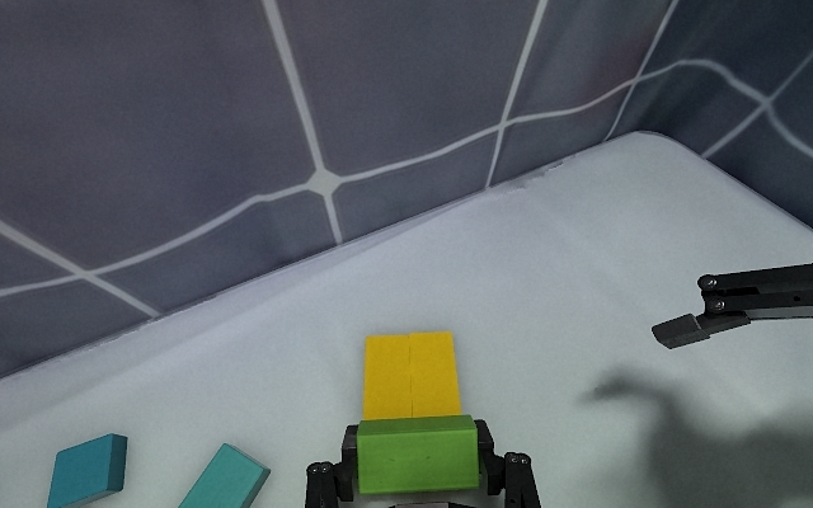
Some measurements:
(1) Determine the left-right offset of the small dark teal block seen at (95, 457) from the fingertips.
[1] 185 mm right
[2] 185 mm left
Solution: [2] 185 mm left
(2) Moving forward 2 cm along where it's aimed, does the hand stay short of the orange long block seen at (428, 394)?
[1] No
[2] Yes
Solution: [2] Yes
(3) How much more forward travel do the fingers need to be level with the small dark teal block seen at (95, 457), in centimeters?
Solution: 1.7 cm
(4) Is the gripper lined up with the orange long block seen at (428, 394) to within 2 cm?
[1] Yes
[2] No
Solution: [1] Yes
